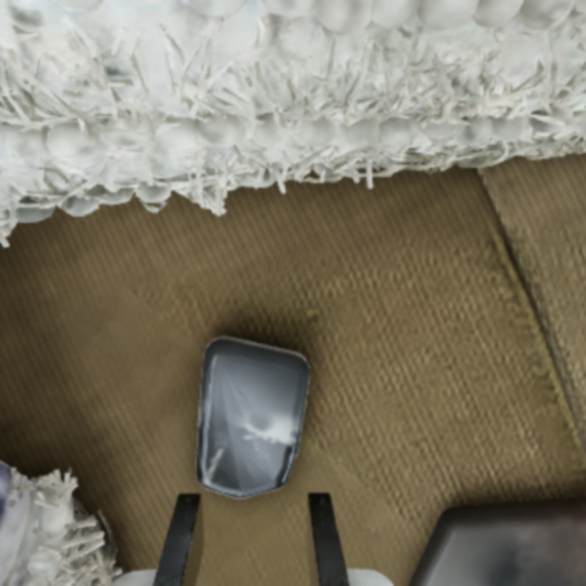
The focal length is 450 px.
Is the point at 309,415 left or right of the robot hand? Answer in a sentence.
To bring the tool in line with the point at 309,415, nudge it right.
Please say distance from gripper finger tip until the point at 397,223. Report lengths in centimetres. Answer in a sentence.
The distance separating the point at 397,223 from the fingertips is 14.3 centimetres.
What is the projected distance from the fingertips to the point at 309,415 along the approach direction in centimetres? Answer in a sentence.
Counting only the direction the gripper points, the point at 309,415 is ahead of the jaw tips by 7.2 centimetres.
